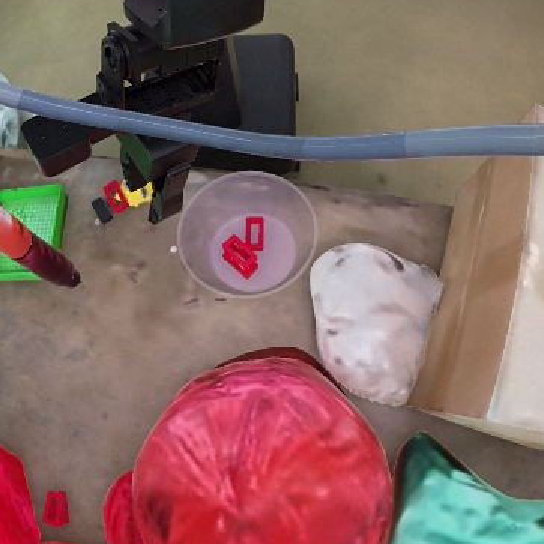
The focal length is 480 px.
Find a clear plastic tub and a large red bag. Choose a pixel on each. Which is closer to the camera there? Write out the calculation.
Clear plastic tub: pixel (280, 214), depth ≈ 63.3 cm
Large red bag: pixel (248, 522), depth ≈ 37.9 cm
Comparison: 37.9 < 63.3
Answer: large red bag
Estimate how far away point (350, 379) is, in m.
0.538
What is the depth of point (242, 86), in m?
1.338
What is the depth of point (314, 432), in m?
0.436
